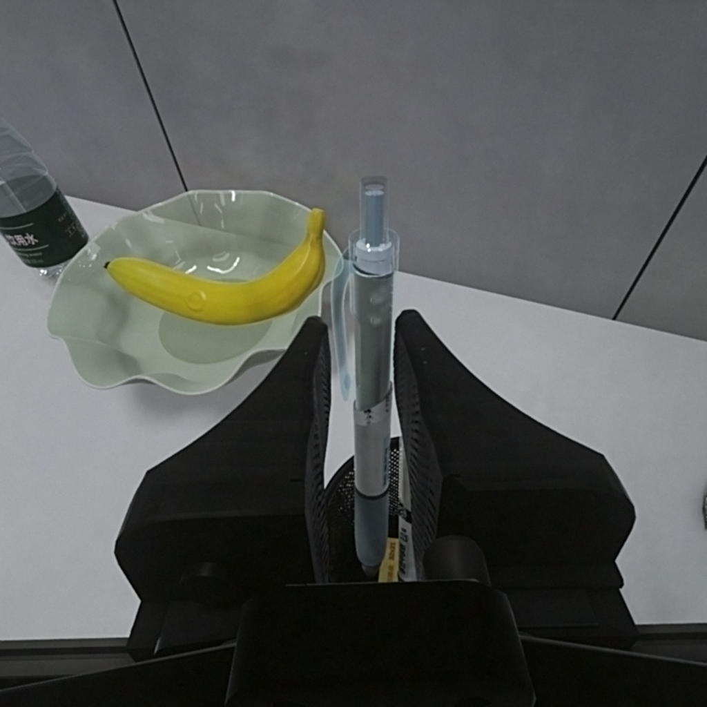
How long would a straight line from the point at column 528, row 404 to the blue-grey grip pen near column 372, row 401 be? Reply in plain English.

Between the point at column 528, row 404 and the blue-grey grip pen near column 372, row 401, the distance is 239 mm.

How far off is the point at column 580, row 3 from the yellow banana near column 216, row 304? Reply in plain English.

The distance separating the yellow banana near column 216, row 304 and the point at column 580, row 3 is roughly 289 mm.

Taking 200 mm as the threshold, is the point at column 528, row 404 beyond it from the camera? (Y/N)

Y

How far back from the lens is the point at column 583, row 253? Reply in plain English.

Along the camera's viewing axis, the point at column 583, row 253 is 343 mm out.

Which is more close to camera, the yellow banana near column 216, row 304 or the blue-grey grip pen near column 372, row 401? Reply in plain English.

Measured from the camera, the closer of the yellow banana near column 216, row 304 and the blue-grey grip pen near column 372, row 401 is the blue-grey grip pen.

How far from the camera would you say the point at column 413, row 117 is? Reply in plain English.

From the lens, the point at column 413, row 117 is about 315 mm away.

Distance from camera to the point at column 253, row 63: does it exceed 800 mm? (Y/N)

N

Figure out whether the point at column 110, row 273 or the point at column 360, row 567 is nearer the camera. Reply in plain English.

Comparing the point at column 360, row 567 and the point at column 110, row 273, the smaller distance from the camera belongs to the point at column 360, row 567.

